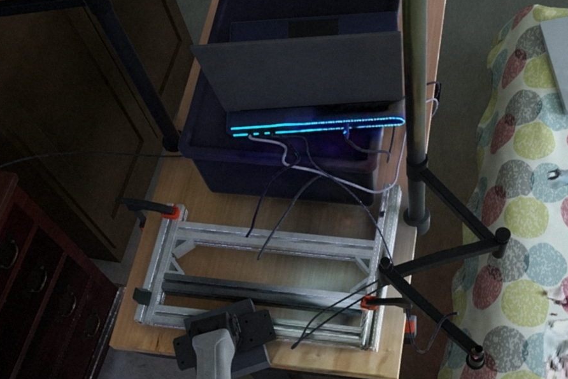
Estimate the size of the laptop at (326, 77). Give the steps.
Actual span ~ 35.5 cm
Opposite edges: (210, 85), (402, 72)
Span in pixels = sqrt((402 - 210)**2 + (85 - 72)**2) = 192 px
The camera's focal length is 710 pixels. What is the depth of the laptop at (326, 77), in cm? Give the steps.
Depth = focal length * actual span / span in pixels = 710 * 35.5 / 192 = 131.3 cm
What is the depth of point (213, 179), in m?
1.518
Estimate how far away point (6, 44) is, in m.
1.623
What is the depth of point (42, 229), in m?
1.721
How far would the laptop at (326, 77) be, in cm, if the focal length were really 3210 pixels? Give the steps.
Depth = focal length * actual span / span in pixels = 3210 * 35.5 / 192 = 593.5 cm
